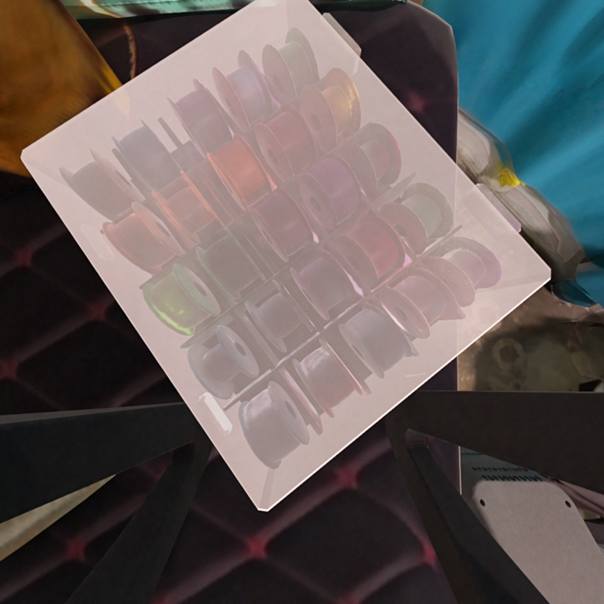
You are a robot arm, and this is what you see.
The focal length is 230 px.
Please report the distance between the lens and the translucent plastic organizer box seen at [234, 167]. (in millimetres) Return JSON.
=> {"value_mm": 63}
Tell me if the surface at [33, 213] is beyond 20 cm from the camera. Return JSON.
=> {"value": false}
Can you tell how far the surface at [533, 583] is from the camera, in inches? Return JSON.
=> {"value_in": 16}
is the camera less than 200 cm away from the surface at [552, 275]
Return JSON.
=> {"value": true}
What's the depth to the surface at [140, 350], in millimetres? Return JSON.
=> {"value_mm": 110}
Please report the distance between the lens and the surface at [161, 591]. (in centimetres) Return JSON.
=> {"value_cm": 10}
